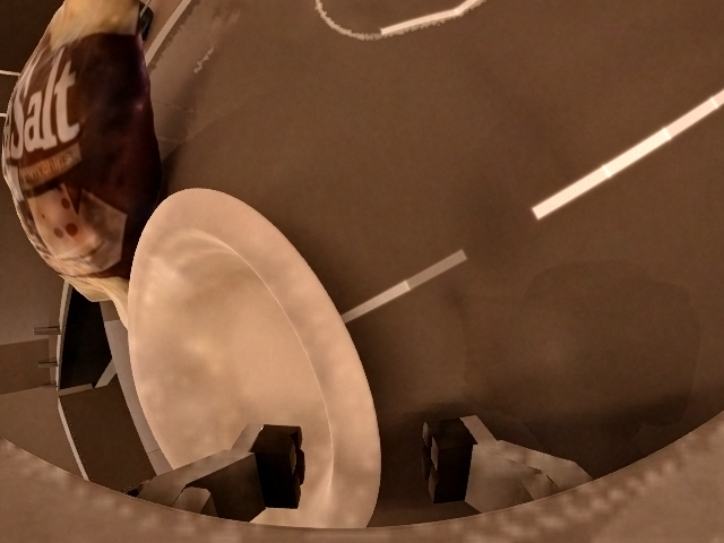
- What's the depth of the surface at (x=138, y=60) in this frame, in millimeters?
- 120 millimeters.
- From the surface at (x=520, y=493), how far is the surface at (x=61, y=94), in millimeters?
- 237 millimeters.
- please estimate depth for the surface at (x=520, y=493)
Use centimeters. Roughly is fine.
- 5 centimeters.
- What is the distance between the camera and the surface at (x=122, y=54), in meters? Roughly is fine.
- 0.11 meters.
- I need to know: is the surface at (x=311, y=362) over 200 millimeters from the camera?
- No.
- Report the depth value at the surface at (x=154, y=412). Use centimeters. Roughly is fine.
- 14 centimeters.
